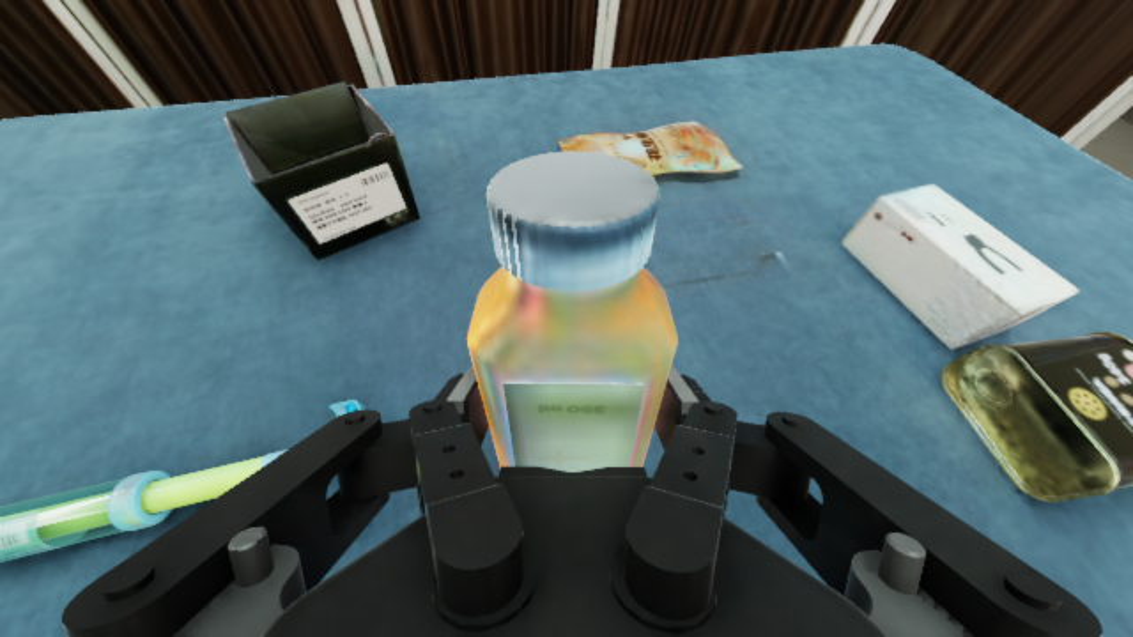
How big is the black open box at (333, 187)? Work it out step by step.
Real span ≈ 13.8 cm
Endpoints: (295, 93), (357, 243)
Apparent span = √((357 - 295)² + (243 - 93)²) = 162 px
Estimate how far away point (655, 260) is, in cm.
35.4
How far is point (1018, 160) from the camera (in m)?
0.464
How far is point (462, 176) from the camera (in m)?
0.415
